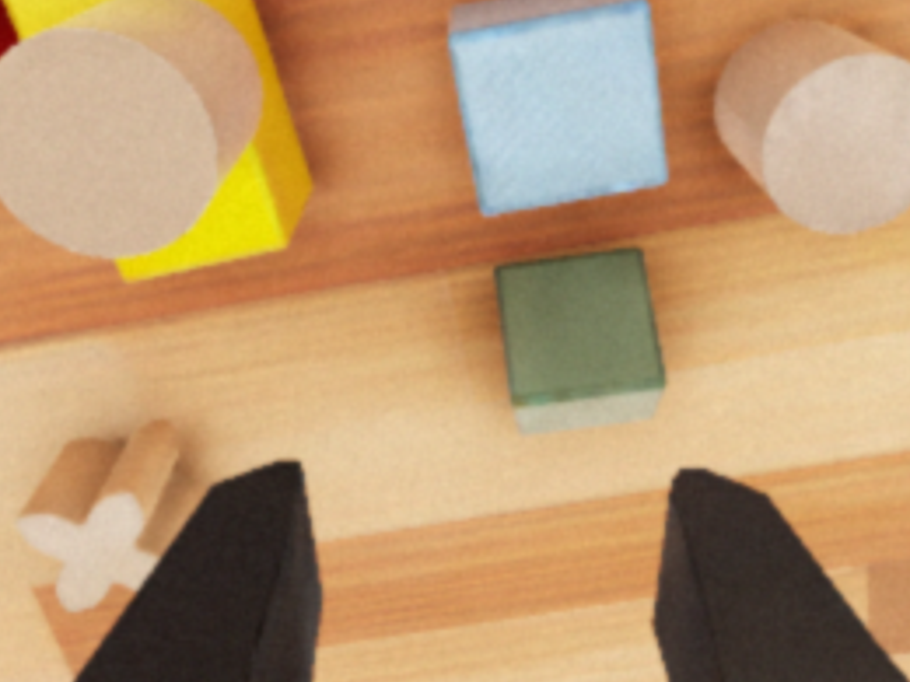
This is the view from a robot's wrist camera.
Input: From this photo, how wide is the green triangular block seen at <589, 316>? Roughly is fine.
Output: around 3 cm
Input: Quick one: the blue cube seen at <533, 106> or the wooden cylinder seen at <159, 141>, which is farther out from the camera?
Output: the blue cube
